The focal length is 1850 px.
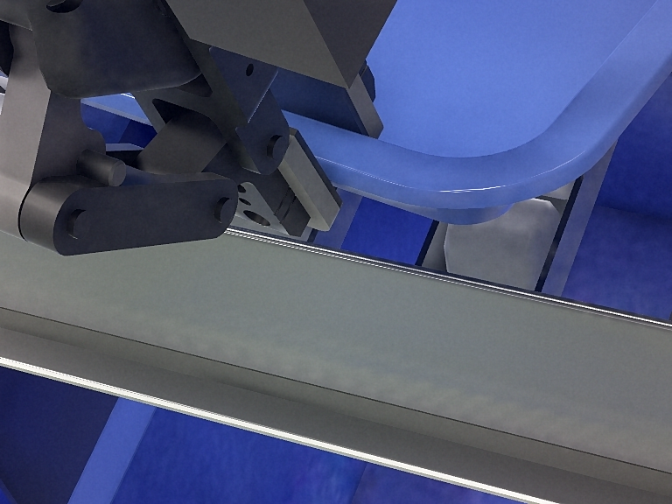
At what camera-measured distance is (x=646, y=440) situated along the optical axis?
451 millimetres

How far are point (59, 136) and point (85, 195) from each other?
0.037 feet

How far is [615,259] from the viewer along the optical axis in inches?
43.25

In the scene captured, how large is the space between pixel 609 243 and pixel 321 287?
0.681 m

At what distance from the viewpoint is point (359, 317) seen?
0.452 metres

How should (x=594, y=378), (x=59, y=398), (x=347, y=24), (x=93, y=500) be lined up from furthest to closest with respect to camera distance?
1. (x=59, y=398)
2. (x=93, y=500)
3. (x=594, y=378)
4. (x=347, y=24)

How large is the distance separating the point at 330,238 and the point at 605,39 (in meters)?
0.109

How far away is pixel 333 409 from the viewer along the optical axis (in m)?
0.506

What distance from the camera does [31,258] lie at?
49.6cm

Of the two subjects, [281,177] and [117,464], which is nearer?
[281,177]

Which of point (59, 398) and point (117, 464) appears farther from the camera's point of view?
point (59, 398)

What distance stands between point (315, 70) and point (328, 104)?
157 millimetres

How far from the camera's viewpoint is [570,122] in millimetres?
396

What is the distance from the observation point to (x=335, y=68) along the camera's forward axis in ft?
0.767

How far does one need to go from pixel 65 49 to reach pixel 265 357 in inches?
8.10

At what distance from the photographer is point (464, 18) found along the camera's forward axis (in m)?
0.483

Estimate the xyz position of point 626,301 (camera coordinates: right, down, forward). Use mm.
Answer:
(170, 29, 1081)

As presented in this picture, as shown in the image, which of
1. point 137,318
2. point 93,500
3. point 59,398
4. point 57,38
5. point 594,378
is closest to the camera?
point 57,38

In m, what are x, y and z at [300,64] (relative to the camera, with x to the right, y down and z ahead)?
(-0.005, -0.024, 0.238)

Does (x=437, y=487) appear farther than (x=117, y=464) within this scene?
Yes

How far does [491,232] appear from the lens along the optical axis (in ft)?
1.675

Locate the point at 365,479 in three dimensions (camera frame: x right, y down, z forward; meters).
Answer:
(0.017, 0.130, 1.054)

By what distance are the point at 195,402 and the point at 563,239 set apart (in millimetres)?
112
